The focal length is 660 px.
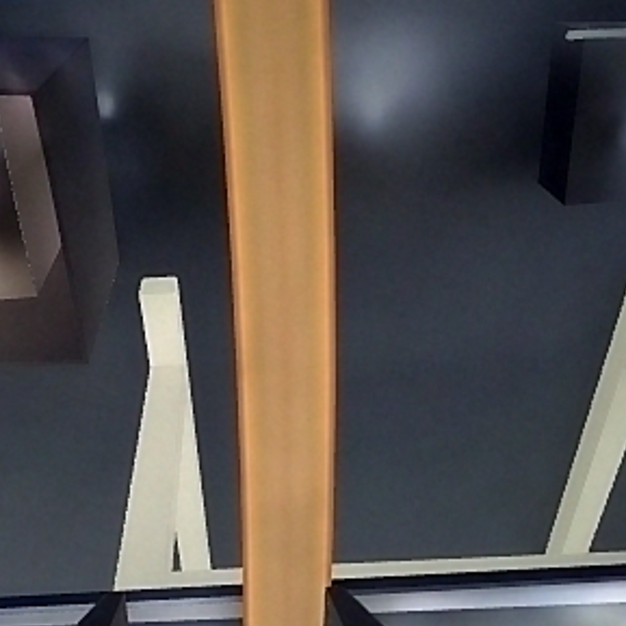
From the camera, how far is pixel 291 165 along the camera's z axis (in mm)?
113

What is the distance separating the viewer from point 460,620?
144 mm

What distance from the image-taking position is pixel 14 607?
0.426 feet

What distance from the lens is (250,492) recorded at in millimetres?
126

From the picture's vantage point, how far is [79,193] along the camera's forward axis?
829 millimetres

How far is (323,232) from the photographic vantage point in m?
0.116

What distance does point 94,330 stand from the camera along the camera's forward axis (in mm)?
881
